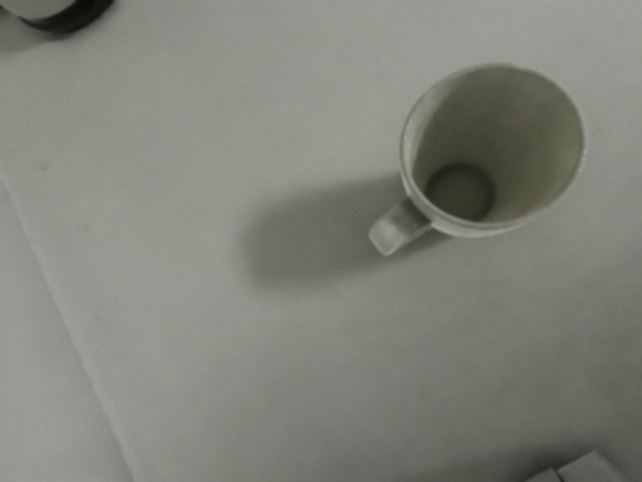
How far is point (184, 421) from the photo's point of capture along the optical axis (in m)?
0.277

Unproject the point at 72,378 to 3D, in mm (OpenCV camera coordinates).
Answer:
(-218, 120, 293)

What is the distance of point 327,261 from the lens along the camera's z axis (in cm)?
25.8

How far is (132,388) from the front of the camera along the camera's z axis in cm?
29.4

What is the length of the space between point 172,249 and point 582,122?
0.291m

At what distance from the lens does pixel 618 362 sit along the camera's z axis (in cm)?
20.4

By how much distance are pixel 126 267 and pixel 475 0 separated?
1.184 ft

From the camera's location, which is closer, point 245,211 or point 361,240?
point 361,240

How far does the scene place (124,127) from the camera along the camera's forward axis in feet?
1.060

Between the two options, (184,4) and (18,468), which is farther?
(184,4)

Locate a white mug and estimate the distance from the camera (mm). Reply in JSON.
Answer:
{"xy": [487, 137], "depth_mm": 194}

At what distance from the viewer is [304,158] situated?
0.889 ft

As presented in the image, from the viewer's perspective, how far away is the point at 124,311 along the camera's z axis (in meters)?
0.303

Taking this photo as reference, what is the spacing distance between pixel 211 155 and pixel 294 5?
146mm

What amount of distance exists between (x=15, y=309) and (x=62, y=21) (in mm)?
286

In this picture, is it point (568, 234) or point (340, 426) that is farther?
point (340, 426)

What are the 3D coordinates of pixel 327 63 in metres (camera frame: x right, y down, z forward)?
(0.006, -0.145, 0.273)

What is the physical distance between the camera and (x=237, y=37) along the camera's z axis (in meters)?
0.299
